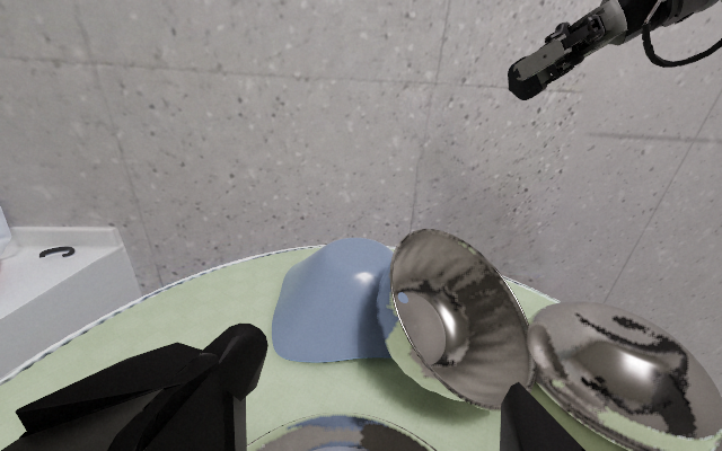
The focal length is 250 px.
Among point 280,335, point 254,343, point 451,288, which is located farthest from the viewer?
point 451,288

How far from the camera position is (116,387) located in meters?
0.04

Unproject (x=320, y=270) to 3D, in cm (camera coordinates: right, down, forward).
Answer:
(-4.3, 4.8, 27.0)

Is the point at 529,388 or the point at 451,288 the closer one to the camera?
the point at 529,388

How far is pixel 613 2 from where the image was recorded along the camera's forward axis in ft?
0.88

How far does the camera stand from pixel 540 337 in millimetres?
201

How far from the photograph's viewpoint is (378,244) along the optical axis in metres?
0.31

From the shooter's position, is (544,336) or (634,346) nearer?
(634,346)

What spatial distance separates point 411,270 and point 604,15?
0.34 meters

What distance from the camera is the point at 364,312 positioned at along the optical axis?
24.6cm

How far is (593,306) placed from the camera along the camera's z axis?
205 mm

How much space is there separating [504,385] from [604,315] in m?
0.09

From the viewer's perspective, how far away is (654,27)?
27.9 cm

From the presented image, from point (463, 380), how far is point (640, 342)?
0.410 ft

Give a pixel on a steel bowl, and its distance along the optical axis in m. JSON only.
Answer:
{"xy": [456, 294], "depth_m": 0.274}

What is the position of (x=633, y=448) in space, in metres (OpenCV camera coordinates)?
(0.166, 0.136, 0.153)

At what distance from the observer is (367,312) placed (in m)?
0.25

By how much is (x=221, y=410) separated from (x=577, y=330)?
0.24 meters
